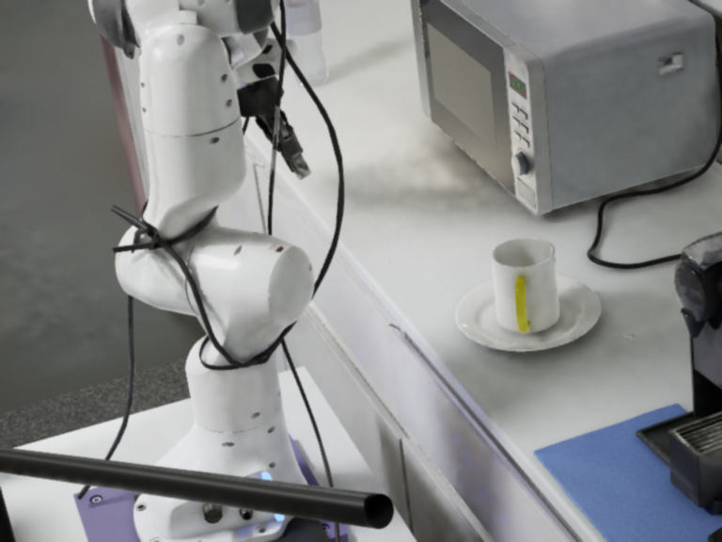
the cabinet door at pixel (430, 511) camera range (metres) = 2.37
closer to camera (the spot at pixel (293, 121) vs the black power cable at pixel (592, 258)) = black power cable at pixel (592, 258)
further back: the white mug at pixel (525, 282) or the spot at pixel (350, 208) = spot at pixel (350, 208)
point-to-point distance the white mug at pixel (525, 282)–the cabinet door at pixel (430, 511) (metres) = 0.46
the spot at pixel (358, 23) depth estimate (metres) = 3.15
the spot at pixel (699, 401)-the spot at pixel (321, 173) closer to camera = spot at pixel (699, 401)
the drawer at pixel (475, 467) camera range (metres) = 2.11
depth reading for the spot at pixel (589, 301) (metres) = 2.15
